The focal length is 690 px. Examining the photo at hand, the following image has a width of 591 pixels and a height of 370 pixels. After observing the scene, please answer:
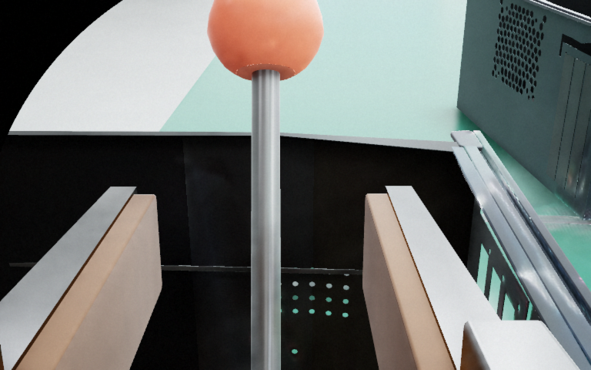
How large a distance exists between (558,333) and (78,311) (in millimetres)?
143

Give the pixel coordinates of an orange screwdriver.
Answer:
[279,28]

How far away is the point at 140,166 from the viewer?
0.321 meters

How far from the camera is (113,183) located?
32.5 centimetres

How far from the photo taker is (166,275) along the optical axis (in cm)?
34.5

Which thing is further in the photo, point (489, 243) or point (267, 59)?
point (489, 243)

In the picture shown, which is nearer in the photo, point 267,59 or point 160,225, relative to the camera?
point 267,59

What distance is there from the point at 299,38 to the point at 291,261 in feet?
0.788

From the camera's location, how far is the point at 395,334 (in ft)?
0.226

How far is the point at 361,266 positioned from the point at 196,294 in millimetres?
85

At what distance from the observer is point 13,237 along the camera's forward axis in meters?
0.337

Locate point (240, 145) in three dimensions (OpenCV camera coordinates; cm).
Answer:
(-2.5, -1.8, 31.6)

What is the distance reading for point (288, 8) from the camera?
0.346 ft

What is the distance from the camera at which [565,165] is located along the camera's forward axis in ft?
2.072

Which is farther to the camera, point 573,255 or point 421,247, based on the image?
point 573,255

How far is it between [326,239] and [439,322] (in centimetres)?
27.1

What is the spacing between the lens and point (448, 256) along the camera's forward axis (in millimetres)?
76

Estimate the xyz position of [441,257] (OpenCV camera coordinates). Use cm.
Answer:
(1.6, 0.8, 7.6)
